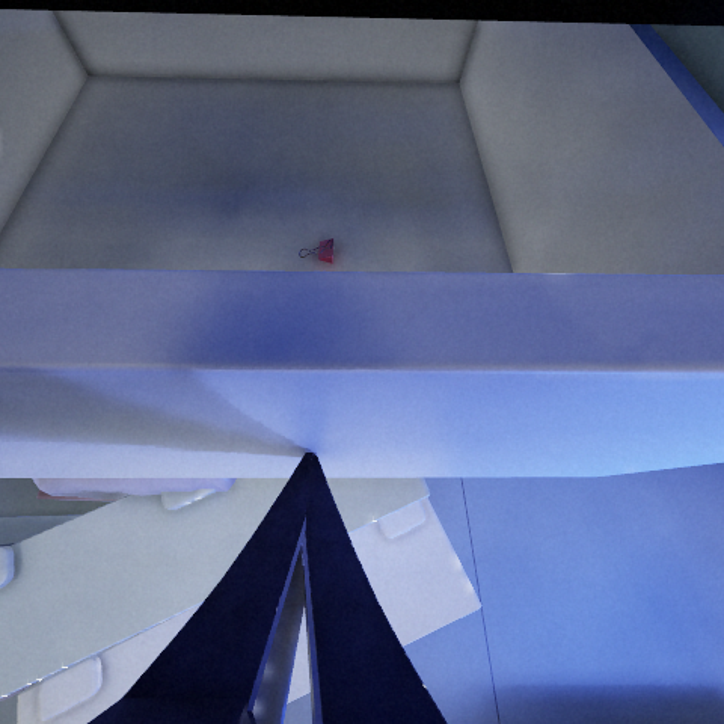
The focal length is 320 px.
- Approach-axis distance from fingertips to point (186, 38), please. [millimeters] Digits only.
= 315
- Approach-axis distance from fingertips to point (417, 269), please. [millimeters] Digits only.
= 151
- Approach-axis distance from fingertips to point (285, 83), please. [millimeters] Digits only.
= 327
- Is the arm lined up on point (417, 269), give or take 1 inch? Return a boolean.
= false
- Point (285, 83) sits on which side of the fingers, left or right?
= left
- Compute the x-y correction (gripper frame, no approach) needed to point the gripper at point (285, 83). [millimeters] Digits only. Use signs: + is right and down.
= [-39, -144]
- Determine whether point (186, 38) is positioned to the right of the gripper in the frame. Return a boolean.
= false
